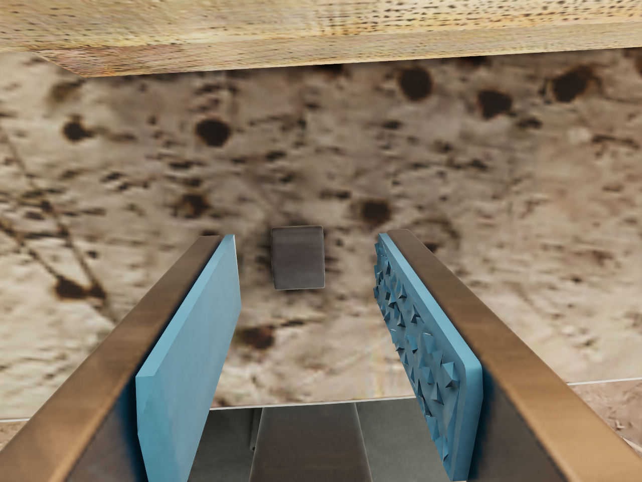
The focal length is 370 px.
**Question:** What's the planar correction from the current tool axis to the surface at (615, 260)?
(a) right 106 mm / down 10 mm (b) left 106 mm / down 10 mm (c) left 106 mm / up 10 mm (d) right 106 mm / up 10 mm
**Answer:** (a)

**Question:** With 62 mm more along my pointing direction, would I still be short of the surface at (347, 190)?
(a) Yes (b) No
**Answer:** (b)

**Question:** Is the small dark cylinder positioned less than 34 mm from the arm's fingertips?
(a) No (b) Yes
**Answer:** (b)

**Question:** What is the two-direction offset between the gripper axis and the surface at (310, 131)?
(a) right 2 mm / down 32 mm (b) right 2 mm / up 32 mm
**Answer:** (b)

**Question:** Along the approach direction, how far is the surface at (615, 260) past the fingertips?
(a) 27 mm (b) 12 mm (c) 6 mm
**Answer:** (a)

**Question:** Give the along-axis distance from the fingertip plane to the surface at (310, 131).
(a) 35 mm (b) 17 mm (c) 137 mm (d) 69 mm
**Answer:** (a)

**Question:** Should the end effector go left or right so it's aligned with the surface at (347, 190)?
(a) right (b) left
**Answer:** (a)

